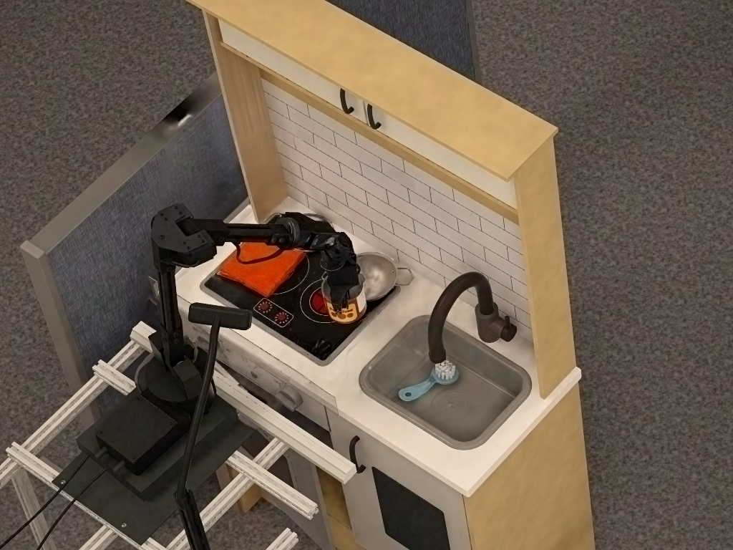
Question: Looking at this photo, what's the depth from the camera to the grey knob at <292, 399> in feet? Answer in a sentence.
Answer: It's roughly 14.0 feet from the lens.

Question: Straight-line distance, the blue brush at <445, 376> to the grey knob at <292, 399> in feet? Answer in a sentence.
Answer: They're about 0.8 feet apart.

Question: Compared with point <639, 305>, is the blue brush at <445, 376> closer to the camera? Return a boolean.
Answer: true

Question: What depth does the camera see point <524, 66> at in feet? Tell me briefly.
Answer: Somewhere near 17.9 feet.

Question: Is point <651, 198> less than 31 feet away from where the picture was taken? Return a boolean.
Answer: true

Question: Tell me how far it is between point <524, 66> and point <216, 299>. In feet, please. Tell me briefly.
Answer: About 4.3 feet apart.

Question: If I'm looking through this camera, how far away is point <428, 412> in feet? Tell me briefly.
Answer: 13.9 feet or so.

